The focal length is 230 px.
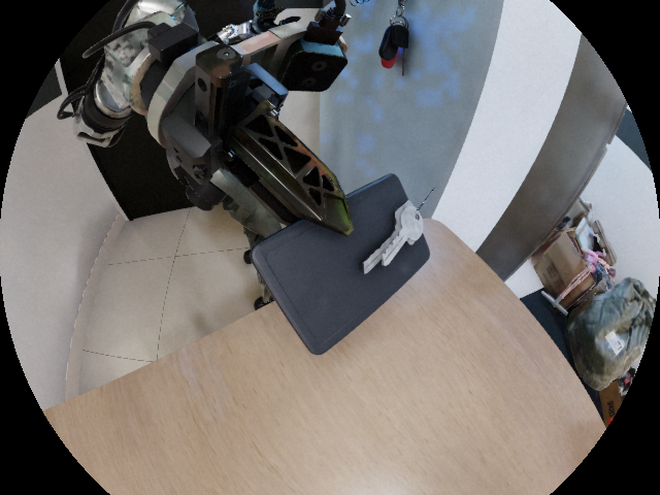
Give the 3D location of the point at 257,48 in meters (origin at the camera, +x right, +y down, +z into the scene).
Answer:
(-0.038, -0.105, 0.084)

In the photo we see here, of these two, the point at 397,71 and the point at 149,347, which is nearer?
the point at 397,71

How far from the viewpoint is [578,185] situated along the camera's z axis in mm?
366

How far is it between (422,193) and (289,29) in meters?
0.243

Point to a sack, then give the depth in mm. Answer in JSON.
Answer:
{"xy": [578, 316], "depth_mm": 771}

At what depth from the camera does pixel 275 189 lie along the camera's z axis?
0.325 ft

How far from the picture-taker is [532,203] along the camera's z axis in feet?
1.233

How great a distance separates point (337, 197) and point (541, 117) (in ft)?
0.908

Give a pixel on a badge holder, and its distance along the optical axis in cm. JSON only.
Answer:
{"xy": [304, 262], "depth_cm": 11.1}

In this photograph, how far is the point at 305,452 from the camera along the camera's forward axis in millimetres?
108

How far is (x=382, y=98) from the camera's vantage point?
0.335 m

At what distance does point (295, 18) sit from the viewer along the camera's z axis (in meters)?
0.420

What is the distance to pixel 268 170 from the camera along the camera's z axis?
0.321 ft

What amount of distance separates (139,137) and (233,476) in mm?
1500

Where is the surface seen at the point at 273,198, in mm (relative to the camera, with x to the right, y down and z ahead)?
(-29, -25, 113)

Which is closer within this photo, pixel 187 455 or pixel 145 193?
pixel 187 455

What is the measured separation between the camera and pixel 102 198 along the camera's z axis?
99.2 cm

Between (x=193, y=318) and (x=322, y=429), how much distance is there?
101.9 centimetres
